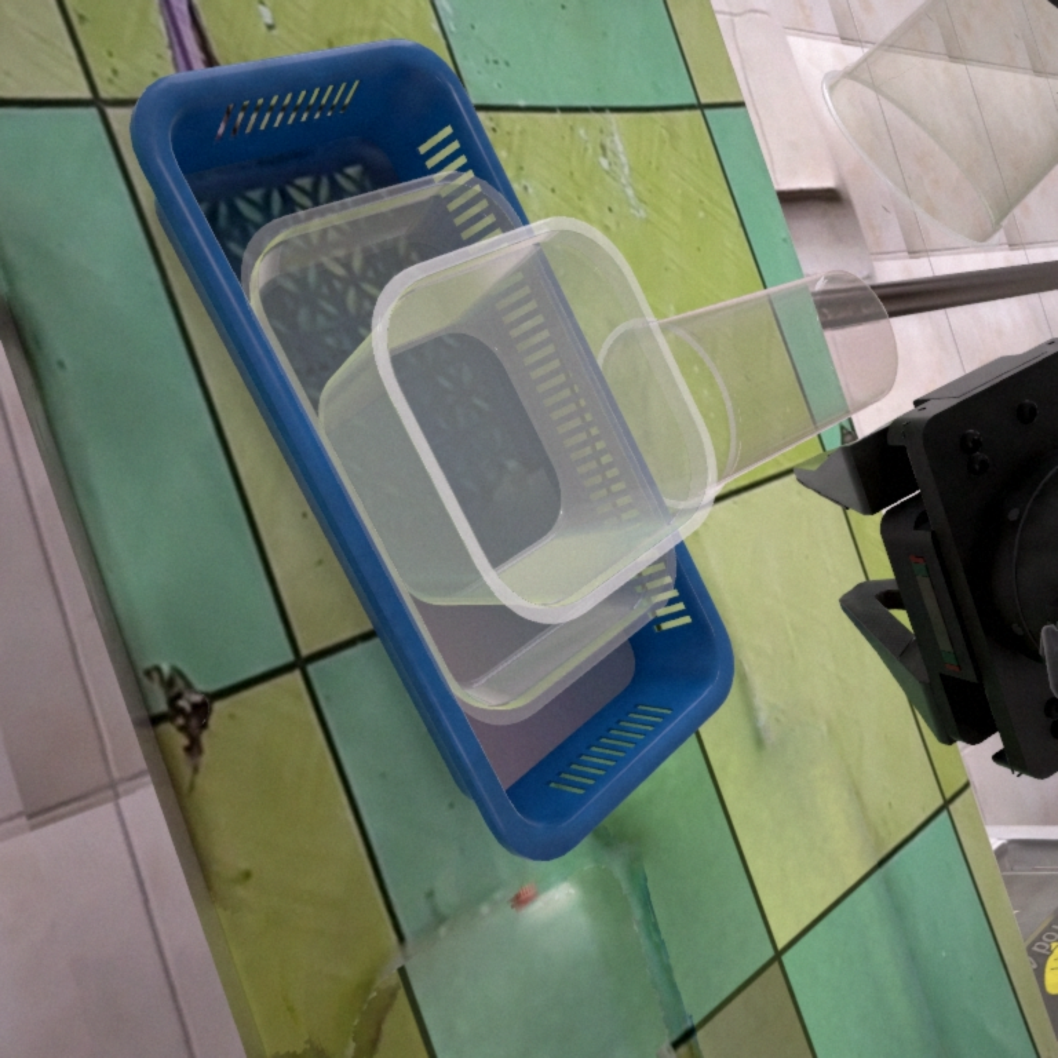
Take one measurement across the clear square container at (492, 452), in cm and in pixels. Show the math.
Physical span ≈ 13.8 cm
Edge pixels: (432, 257), (603, 599)
Apparent span = √((603 - 432)² + (599 - 257)²) = 382 px
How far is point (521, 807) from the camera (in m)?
0.441
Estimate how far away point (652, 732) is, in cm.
46.8
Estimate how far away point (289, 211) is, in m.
0.454
